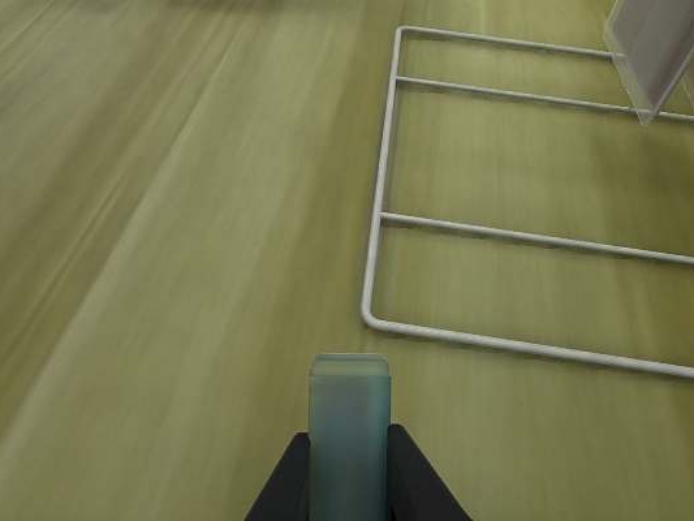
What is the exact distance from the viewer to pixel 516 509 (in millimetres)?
187

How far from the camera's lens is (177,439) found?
194mm

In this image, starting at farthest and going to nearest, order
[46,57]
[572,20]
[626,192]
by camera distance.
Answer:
[572,20] > [46,57] > [626,192]

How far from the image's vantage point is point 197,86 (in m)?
0.329

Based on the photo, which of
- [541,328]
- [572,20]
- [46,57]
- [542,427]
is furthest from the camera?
[572,20]

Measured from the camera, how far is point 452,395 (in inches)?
8.36

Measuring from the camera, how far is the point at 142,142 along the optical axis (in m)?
0.293

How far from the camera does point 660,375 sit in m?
0.225

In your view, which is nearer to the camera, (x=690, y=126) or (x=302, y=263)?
(x=302, y=263)

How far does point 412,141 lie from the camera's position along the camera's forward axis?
310 millimetres

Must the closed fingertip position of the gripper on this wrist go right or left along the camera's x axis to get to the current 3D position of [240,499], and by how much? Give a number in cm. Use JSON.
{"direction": "left", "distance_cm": 3.7}

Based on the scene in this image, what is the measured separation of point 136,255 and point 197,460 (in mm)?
101

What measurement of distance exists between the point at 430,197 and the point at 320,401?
0.642 ft

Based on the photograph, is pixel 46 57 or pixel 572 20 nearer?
pixel 46 57

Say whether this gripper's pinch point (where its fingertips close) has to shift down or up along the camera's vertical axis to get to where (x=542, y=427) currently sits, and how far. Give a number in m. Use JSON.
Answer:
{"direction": "down", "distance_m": 0.025}

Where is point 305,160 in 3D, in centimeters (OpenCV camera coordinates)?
(-2.3, -5.5, 29.3)

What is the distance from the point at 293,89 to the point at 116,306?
7.01 inches

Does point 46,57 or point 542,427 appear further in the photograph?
point 46,57

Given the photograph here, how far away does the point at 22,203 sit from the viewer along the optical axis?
259 millimetres

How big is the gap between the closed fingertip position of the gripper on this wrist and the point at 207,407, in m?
0.108

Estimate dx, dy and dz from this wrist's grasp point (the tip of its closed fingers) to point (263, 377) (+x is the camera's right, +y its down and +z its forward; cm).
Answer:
(-3.3, 0.7, 10.2)

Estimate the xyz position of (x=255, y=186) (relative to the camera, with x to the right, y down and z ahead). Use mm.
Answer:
(-47, -38, 278)

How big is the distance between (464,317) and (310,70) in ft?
0.658

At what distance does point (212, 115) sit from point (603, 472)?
10.37 inches

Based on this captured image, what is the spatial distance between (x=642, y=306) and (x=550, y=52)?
220 mm

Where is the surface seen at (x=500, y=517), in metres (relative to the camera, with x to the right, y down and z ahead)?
(0.053, 0.089, 0.185)

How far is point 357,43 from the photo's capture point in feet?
1.226
